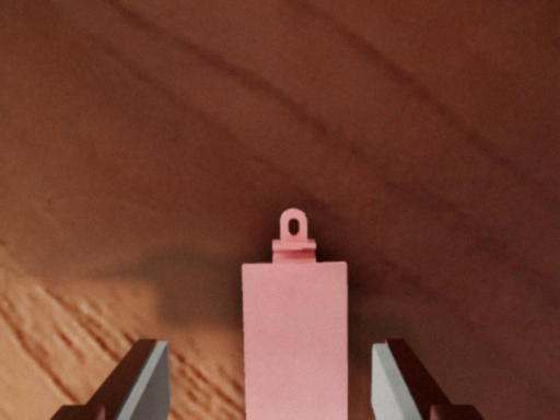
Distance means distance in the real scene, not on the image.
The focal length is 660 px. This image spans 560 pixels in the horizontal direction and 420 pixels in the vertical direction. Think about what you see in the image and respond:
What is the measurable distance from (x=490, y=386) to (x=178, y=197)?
92 millimetres

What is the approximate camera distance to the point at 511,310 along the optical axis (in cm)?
16.6

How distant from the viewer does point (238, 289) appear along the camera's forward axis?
0.166m

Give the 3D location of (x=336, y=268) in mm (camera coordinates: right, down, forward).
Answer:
(13, 14, 158)

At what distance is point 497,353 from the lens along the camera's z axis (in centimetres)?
16.6

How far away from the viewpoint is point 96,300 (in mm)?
166

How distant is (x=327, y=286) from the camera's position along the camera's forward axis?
0.520 feet

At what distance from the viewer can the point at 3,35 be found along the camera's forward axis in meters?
0.163

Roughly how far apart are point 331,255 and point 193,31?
0.065 meters

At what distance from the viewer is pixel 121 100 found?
0.164 metres

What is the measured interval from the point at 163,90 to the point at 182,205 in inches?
1.14

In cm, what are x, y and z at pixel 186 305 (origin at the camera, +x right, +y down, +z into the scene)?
(-2.4, 2.4, 16.6)

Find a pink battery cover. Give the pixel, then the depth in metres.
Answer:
(295, 353), 0.161 metres

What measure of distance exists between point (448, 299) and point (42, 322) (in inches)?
4.04

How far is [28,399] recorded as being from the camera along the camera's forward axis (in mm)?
167
